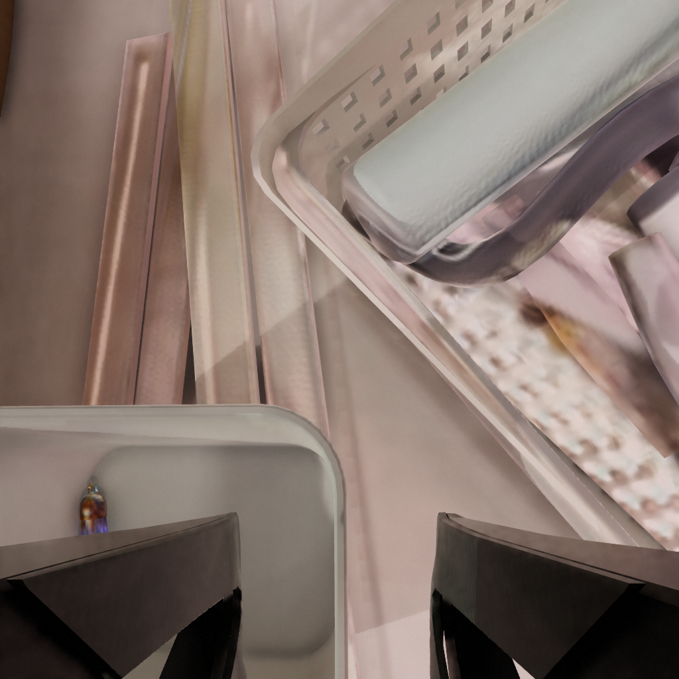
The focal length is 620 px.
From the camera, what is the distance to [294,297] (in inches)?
7.80

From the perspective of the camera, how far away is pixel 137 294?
20.3cm

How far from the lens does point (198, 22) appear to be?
20.9 cm

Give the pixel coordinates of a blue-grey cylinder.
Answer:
(528, 101)

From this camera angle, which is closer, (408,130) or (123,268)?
(408,130)

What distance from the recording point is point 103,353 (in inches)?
7.89

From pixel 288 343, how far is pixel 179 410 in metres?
0.085

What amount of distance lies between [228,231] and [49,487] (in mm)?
92

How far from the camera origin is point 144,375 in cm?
19.8

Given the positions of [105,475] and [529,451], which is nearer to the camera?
[529,451]

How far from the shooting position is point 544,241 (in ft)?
0.571

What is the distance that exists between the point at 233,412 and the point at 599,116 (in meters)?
0.132

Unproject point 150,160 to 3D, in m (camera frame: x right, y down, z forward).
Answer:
(-0.064, -0.061, 0.211)

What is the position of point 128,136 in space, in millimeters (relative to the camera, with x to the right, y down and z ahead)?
(-73, -70, 213)

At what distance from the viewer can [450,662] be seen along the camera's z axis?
0.081 metres

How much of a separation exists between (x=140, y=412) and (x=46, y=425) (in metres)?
0.030

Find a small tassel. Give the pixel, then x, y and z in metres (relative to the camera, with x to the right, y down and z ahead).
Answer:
(97, 513), at (-0.071, 0.051, 0.181)

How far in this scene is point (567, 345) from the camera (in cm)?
17.6
